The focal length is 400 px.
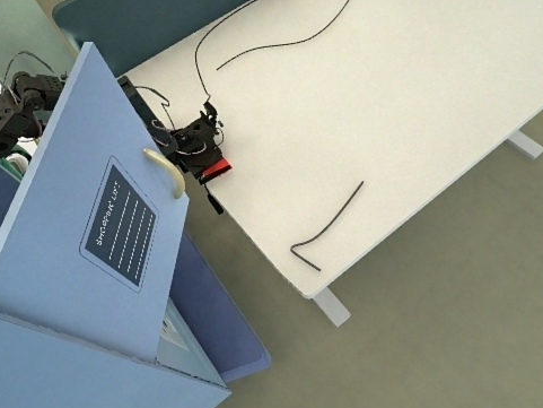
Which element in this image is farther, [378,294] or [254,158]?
[378,294]

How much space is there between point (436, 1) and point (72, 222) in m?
1.10

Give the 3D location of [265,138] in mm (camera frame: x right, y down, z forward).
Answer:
(-13, -151, 933)

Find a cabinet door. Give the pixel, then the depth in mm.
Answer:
(84, 270), 386 mm

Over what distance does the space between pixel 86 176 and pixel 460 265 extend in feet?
4.69

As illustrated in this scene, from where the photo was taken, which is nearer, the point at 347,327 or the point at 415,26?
the point at 415,26

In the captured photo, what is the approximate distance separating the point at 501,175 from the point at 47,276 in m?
1.73

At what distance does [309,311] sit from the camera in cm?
147.5

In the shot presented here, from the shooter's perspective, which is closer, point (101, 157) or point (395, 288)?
point (101, 157)

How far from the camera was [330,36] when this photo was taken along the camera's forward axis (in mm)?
1068

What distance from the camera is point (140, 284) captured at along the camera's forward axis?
498mm

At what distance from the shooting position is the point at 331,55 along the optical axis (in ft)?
3.39

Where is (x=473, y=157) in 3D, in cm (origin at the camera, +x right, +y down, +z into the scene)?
(42.6, -9.7, 84.1)

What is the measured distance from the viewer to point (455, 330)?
54.31 inches

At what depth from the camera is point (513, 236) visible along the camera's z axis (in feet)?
4.96

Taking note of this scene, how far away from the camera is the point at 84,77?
381 millimetres

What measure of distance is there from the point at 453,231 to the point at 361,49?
2.835ft

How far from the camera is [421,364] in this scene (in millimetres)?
1343
